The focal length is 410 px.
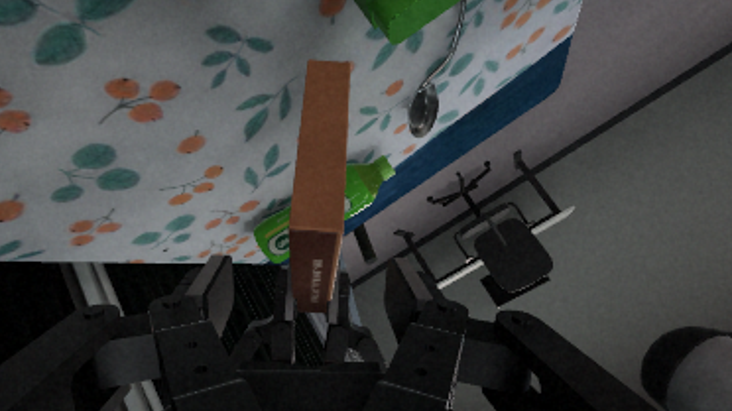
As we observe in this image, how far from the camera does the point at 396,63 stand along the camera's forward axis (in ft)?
1.405

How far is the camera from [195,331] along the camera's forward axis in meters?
0.084

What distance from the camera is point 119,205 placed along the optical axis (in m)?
0.367

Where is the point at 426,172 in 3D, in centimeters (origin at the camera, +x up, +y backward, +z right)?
(5.7, -78.8, 10.1)

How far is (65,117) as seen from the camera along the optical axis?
260mm

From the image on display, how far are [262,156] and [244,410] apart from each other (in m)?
0.395

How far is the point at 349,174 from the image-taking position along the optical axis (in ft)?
1.766

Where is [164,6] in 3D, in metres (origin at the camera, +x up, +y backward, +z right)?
(0.116, -0.241, -0.122)

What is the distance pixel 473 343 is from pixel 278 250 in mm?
465

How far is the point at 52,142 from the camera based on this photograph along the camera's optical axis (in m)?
0.270

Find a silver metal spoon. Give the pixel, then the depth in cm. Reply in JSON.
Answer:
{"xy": [427, 101], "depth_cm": 50.9}

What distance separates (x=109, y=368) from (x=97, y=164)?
27.5 cm

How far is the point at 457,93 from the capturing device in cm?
56.4

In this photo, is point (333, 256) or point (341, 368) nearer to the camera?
point (341, 368)

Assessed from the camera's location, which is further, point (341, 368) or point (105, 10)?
point (105, 10)

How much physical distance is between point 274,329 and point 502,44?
1.429ft

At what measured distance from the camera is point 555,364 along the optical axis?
0.093 metres

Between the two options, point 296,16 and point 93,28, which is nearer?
point 93,28
